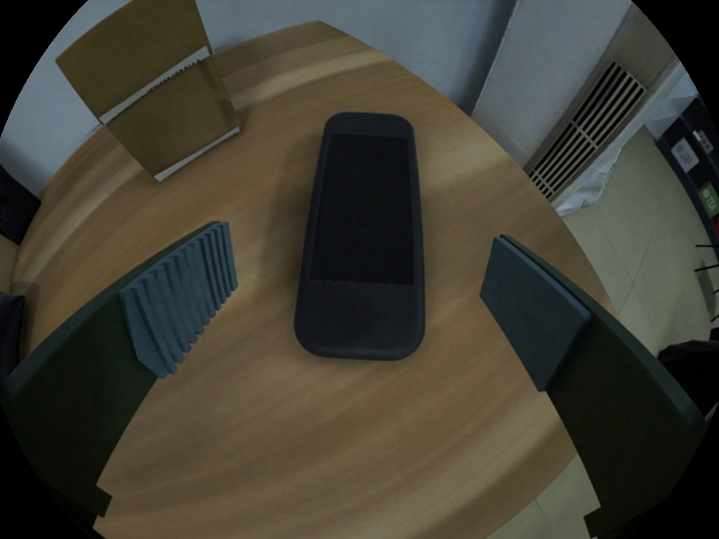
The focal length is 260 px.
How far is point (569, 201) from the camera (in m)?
0.948
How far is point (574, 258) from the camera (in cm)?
15.4
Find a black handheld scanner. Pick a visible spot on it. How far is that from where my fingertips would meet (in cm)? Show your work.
Where the fingertips would meet: at (358, 260), depth ≈ 8.3 cm
Black handheld scanner: at (346, 268), depth ≈ 12.2 cm
Forward = object depth − fingertip depth = 12.2 − 8.3 = 3.9 cm
Right of the fingertips ≈ -0.6 cm
Down from the fingertips ≈ 0.2 cm
Total distance = √(forward² + right² + down²) = √(3.9² + (-0.6)² + 0.2²) = 4.0 cm
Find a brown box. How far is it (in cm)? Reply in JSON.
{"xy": [180, 36], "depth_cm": 8.8}
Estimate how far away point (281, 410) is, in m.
0.122
